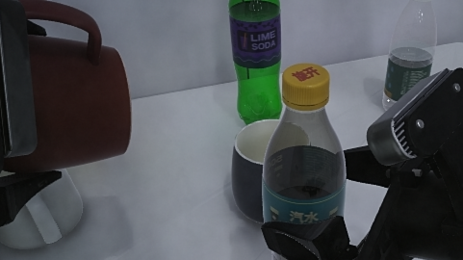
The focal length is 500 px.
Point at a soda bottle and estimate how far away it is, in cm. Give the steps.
Position in the image: (298, 177)
Opposite edges: (263, 159), (344, 159)
Size in the image = 344 - 263 = 81 px
Physical size ≈ 5.7 cm
Distance from the camera = focal length · physical size / size in the image = 500 · 5.7 / 81 = 35.2 cm
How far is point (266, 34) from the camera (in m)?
0.586
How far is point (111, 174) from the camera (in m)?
0.619
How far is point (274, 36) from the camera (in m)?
0.596
